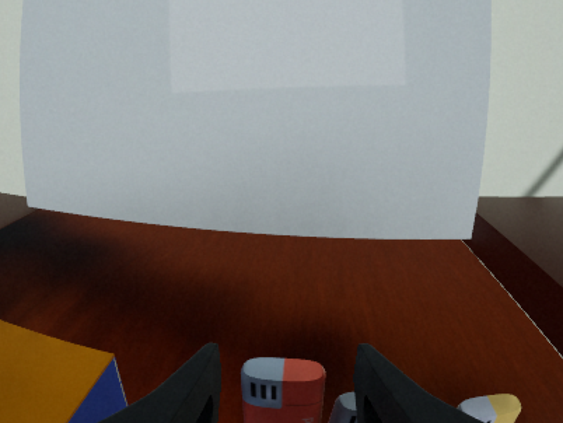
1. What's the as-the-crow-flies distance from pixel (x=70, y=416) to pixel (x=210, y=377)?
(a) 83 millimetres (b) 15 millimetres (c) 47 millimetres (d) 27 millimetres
c
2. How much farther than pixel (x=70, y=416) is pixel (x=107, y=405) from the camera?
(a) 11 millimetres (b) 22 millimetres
b
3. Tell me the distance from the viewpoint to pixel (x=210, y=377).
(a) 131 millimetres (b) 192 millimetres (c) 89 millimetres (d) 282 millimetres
c
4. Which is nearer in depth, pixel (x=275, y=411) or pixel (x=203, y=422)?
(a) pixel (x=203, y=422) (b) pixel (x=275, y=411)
a
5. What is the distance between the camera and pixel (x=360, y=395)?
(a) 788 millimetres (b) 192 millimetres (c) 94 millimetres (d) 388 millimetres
c
